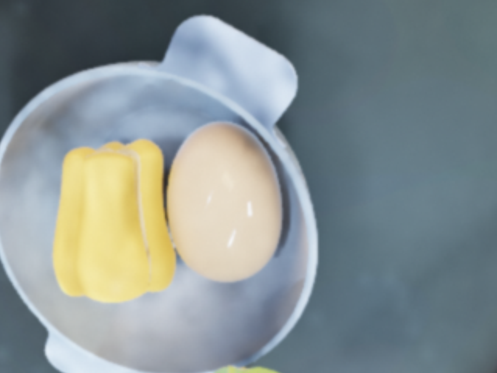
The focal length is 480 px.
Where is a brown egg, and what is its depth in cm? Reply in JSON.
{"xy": [207, 167], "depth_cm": 15.4}
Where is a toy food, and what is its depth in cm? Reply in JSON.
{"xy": [111, 264], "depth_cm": 15.0}
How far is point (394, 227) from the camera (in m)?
0.205
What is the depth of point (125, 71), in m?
0.131
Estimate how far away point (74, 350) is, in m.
0.161
